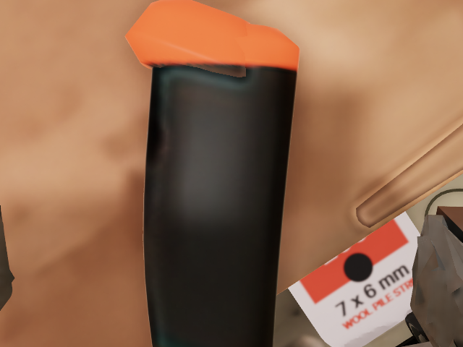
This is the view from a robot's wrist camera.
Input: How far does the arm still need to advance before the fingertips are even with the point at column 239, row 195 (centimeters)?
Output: 4.8 centimeters
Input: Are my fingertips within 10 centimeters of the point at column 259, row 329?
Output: Yes
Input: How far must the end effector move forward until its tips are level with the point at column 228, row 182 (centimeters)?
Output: 4.9 centimeters
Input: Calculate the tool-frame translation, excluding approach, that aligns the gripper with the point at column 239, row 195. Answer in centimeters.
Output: Right 0.5 centimeters and down 1.1 centimeters
